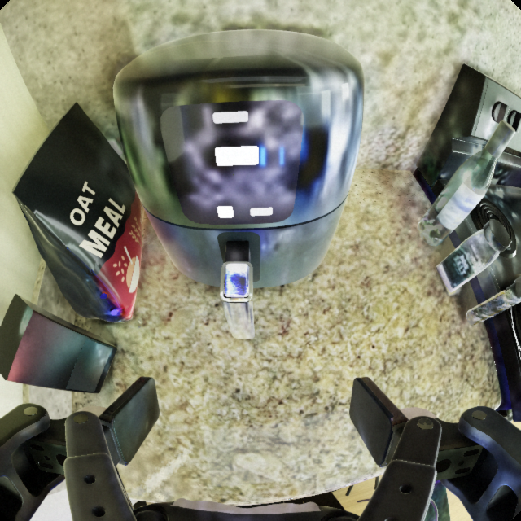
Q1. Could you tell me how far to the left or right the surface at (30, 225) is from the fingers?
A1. Around 11.2 inches to the left.

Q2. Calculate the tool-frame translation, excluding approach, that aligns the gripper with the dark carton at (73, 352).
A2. You'd move 9.0 inches to the left and 2.1 inches down.

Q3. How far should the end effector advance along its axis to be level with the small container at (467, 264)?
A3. 8.8 inches from the fingertips.

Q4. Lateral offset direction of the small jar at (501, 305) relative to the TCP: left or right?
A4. From what I can see, right.

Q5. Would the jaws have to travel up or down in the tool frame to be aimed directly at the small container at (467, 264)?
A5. In the end effector's frame, the vertical direction toward the small container at (467, 264) is up.

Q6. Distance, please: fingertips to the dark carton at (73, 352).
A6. Looks like 10.4 inches.

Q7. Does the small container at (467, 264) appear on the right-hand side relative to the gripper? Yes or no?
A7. Yes

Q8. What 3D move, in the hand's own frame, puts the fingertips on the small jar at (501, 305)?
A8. Using the gripper's own axes, the move from the fingertips to the small jar at (501, 305) is 16.0 inches to the right, 0.5 inches down and 6.5 inches forward.

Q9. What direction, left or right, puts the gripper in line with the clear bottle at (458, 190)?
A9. Right.

